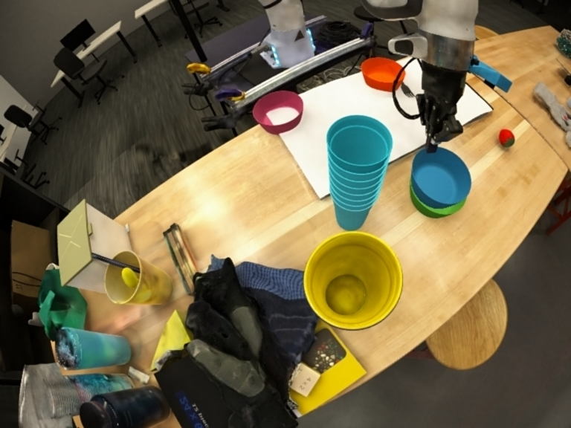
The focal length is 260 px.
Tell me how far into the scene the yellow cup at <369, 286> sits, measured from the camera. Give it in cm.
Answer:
About 30.9 cm.
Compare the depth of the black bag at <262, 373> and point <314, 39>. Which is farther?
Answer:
Point <314, 39>.
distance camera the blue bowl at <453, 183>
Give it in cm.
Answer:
About 41.9 cm.
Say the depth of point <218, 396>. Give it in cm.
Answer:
About 33.3 cm.
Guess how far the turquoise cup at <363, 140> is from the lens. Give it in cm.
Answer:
About 31.1 cm.
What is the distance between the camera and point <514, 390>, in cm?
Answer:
About 84.9 cm.
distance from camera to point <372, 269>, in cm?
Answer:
About 27.4 cm.
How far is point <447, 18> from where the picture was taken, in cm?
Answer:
About 21.0 cm.
